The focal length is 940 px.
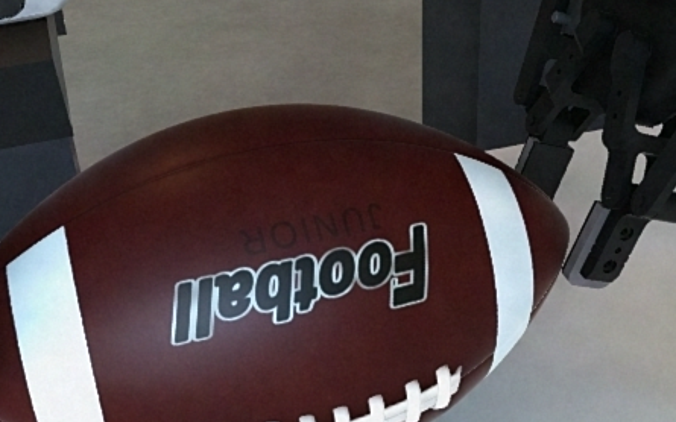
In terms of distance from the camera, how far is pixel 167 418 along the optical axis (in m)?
0.312

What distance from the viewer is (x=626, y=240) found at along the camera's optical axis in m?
0.381

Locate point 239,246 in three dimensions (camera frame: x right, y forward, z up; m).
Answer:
(-0.032, 0.308, -0.012)

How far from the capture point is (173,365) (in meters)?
0.305

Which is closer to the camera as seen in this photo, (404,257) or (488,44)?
(404,257)

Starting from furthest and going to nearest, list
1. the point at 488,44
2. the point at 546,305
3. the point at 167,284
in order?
the point at 488,44 > the point at 546,305 > the point at 167,284

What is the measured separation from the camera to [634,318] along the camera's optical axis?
1.561 feet

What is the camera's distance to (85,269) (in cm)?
31.3

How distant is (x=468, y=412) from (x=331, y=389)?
0.126m

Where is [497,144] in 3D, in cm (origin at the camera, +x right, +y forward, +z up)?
(15.1, 89.2, 6.2)

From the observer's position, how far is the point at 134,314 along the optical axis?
306mm

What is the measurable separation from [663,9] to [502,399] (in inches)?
7.21

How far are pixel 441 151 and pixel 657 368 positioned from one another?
0.171 meters

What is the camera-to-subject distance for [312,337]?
309 millimetres

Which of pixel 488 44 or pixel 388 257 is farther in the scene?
pixel 488 44

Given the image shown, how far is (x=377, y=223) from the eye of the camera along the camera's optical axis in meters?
0.321

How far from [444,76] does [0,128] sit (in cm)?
72.8
